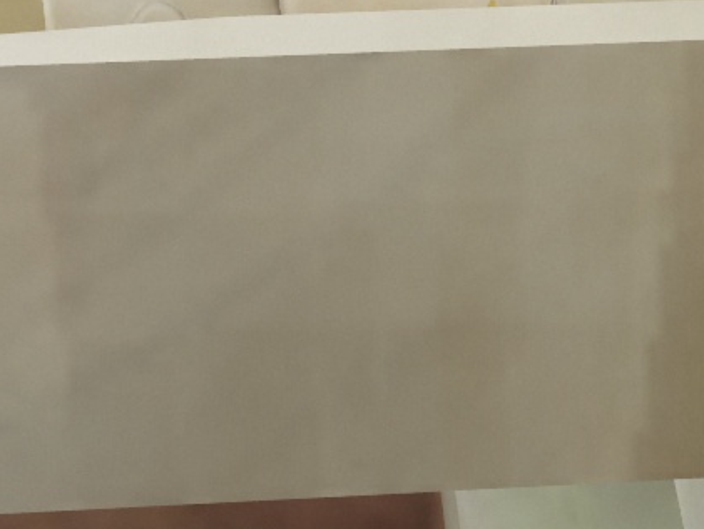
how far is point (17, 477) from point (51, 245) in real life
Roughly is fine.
about 0.06 m

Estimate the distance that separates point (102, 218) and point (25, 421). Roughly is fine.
about 0.06 m

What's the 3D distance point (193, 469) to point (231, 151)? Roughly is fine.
about 0.08 m

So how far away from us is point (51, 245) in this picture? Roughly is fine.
about 0.49 m

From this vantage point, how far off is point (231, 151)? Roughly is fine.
about 0.47 m

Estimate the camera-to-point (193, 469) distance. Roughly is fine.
about 0.53 m

